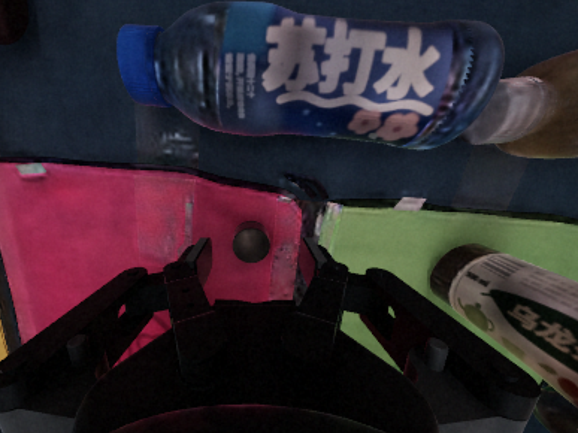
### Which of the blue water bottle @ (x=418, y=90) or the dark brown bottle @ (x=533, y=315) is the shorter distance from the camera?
The nearer one is the blue water bottle.

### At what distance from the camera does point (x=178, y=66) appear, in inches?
Looks like 4.4in.

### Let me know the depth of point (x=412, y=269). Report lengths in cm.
It's roughly 24.5cm from the lens.

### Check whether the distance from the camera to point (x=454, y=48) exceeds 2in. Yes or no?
yes

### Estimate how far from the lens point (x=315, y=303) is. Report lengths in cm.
Roughly 7.7cm from the viewpoint.

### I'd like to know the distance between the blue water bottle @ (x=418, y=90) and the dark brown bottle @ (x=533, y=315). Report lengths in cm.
Roughly 15.7cm.

